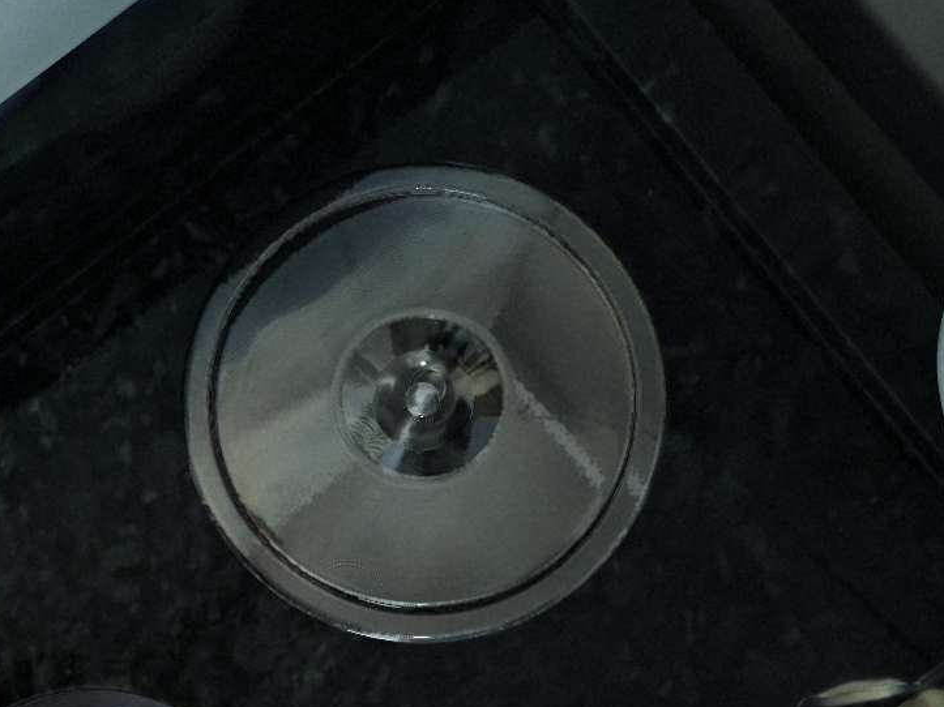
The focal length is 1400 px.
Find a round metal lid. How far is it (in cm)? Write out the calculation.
Pixel: (409, 376)
Edge pixels: (211, 401), (634, 401)
Apparent size = 634 - 211 = 423 px
Real size ≈ 20.3 cm
Distance from the camera = focal length × real size / apparent size = 1400 × 20.3 / 423 = 67.2 cm
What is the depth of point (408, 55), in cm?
69.1
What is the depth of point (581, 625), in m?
0.669
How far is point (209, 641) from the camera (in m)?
0.672
